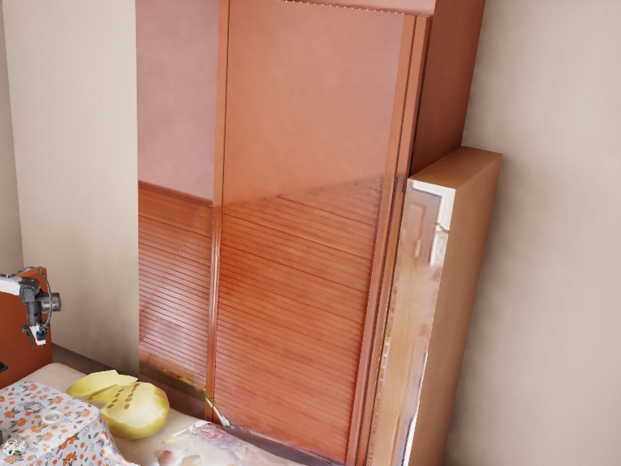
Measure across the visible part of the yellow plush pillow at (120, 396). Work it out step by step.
Real span ≈ 37.1 cm
Edges: (93, 372), (157, 431)
Span in the image = √((157 - 93)² + (431 - 372)²) = 87 px
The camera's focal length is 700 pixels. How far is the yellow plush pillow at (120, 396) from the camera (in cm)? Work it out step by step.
Depth = focal length · real span / span in the image = 700 · 37.1 / 87 = 298.5 cm
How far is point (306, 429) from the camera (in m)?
2.88
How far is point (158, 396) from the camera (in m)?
2.89
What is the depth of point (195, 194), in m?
2.85
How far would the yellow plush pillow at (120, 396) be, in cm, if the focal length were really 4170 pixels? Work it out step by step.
Depth = focal length · real span / span in the image = 4170 · 37.1 / 87 = 1778.2 cm
